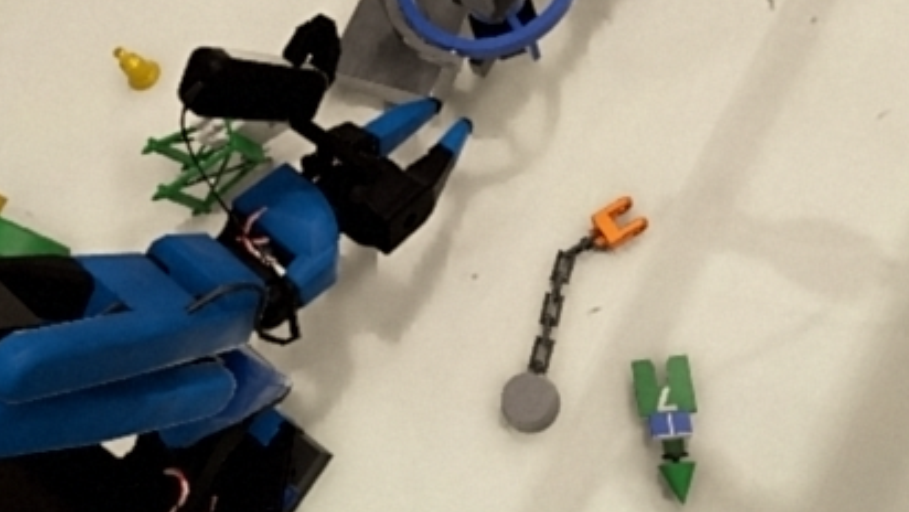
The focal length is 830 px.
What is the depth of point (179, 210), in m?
0.60
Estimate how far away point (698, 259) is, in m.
0.51
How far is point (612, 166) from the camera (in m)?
0.55
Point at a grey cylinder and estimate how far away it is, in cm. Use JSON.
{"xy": [537, 393], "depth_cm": 48.0}
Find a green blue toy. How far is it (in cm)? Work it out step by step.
Position in the image: (674, 411)
Opposite edges: (663, 386), (683, 505)
Apparent size = √((683 - 663)² + (505 - 386)²) = 121 px
Actual size ≈ 6.3 cm
Depth = focal length × actual size / apparent size = 830 × 6.3 / 121 = 43.2 cm
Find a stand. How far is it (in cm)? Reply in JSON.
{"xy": [382, 51], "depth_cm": 58.1}
